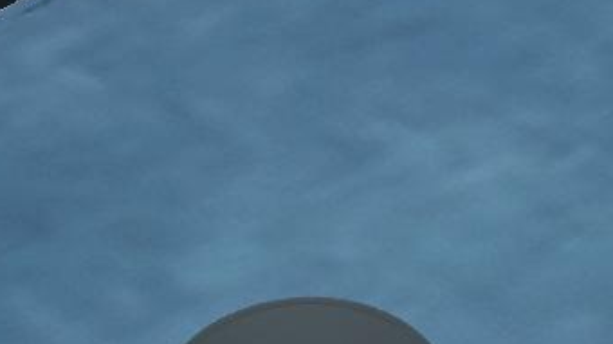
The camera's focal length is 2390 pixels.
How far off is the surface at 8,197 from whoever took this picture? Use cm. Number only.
74.6
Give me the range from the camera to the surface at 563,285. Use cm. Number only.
70.2
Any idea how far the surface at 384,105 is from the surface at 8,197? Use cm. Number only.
12.5
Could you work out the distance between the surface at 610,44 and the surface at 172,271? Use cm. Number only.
17.9
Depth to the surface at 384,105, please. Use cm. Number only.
77.6
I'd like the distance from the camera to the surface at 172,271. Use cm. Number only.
71.5
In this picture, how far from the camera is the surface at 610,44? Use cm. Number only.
79.7
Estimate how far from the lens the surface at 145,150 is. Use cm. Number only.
76.2
